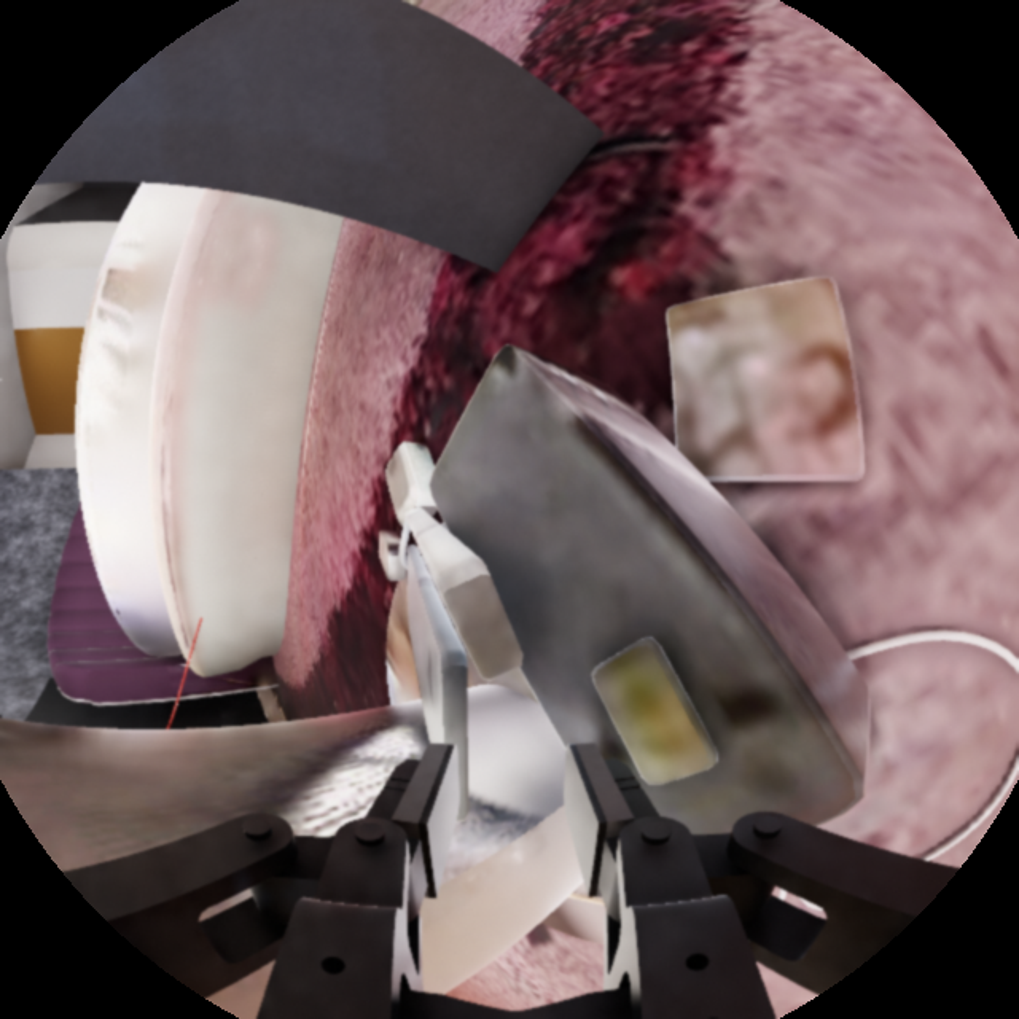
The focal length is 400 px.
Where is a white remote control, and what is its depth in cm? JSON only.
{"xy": [459, 573], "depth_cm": 10.2}
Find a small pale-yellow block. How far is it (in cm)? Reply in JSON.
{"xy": [666, 749], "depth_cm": 8.9}
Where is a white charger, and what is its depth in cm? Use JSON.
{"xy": [389, 542], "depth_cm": 34.3}
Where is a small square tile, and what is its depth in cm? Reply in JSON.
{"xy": [765, 355], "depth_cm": 13.2}
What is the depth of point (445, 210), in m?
0.21
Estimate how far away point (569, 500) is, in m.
0.12
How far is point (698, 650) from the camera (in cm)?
9.0
